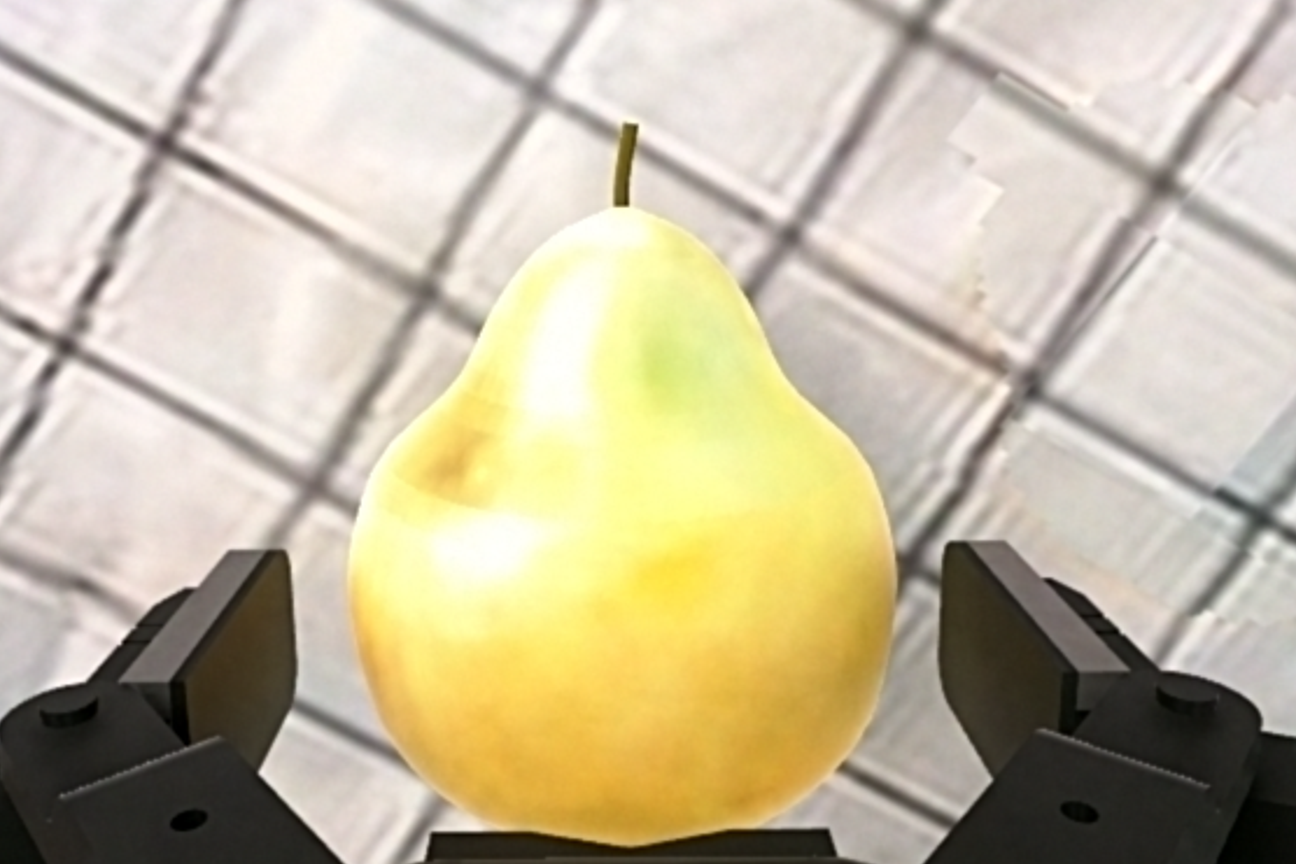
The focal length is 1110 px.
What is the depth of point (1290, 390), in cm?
18.8
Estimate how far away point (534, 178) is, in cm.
18.2
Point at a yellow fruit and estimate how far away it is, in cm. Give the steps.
Pixel: (707, 548)
Edge pixels: (467, 363), (773, 817)
Apparent size = sqrt((773 - 467)**2 + (817 - 363)**2) = 547 px
True size ~ 6.5 cm
Distance from the camera = focal length * true size / apparent size = 1110 * 6.5 / 547 = 13.2 cm
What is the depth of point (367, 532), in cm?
13.9
